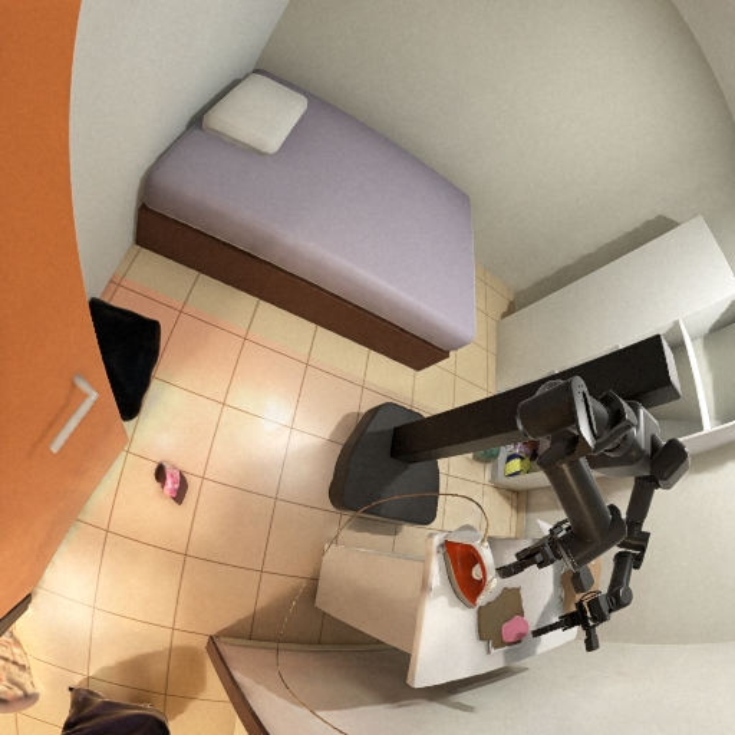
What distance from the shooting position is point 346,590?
136.4cm

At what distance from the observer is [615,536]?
0.497 metres

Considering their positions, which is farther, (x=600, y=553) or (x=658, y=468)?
(x=658, y=468)

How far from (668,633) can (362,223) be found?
9.544ft

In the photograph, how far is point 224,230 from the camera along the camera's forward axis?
1.479 meters

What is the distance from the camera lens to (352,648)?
59.63 inches

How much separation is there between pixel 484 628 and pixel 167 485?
4.315 ft

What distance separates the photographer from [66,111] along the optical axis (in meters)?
0.135

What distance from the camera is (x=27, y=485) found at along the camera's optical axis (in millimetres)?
447

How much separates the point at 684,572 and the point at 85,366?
2678 mm

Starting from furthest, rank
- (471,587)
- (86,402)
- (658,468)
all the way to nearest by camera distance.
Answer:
(471,587) → (658,468) → (86,402)

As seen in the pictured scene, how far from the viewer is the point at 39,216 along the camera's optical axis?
18.1 cm

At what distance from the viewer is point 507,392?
4.178 feet

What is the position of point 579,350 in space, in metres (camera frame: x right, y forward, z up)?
(1.462, 2.263, 0.114)

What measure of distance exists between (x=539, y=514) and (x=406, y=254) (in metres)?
2.069

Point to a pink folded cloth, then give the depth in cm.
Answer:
(521,630), 93.3 cm

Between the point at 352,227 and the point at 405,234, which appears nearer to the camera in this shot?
the point at 352,227

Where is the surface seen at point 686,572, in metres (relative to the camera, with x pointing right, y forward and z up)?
(1.820, 1.307, -1.166)
